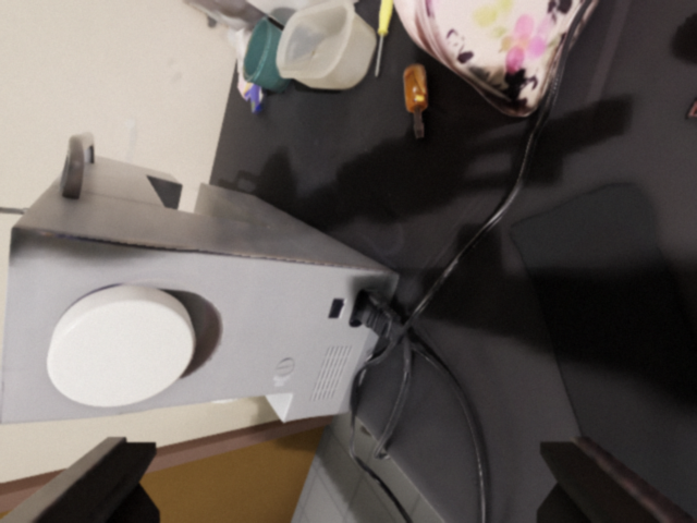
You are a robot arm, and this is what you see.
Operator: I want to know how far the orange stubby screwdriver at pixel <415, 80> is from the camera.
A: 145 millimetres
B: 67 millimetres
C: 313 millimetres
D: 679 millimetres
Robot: C
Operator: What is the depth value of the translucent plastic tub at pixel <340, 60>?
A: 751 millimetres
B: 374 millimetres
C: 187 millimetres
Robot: B
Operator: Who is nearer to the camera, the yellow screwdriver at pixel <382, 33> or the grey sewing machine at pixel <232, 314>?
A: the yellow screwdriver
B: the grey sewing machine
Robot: B
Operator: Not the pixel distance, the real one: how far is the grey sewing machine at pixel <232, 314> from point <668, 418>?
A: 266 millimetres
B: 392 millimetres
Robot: A
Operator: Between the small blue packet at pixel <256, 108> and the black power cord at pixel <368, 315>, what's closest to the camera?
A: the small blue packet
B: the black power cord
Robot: B
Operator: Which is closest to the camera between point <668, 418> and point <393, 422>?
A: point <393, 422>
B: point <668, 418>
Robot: B
